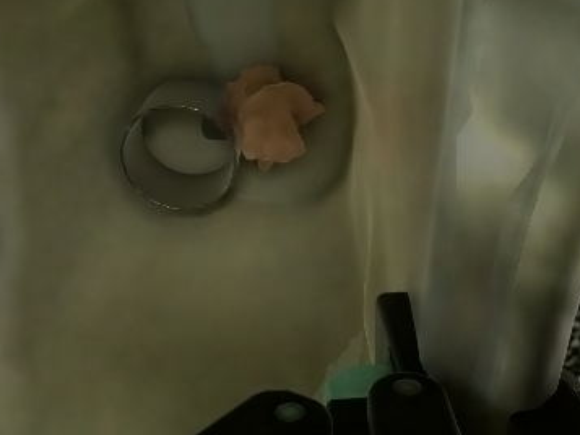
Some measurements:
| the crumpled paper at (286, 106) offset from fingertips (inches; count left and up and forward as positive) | [1, 0, 8] |
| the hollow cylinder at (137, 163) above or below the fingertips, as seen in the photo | above |
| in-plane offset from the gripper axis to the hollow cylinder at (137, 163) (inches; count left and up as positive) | [4, -1] |
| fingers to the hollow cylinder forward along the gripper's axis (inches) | 9 |
